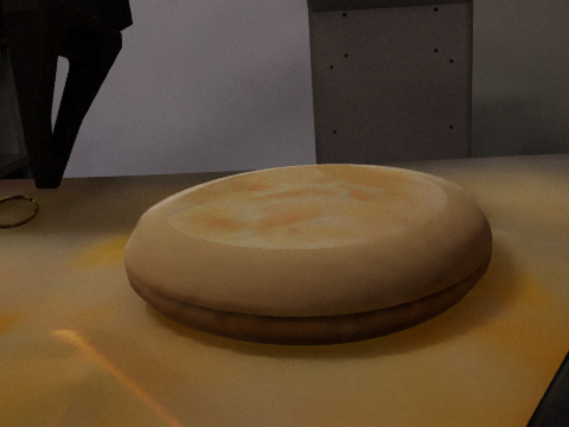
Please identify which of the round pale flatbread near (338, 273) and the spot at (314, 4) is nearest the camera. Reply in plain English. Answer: The nearer one is the round pale flatbread near (338, 273).
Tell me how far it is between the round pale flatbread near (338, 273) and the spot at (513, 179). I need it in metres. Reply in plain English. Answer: Around 0.162 m.
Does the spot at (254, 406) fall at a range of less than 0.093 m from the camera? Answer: Nope
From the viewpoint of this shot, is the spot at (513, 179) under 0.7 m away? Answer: Yep
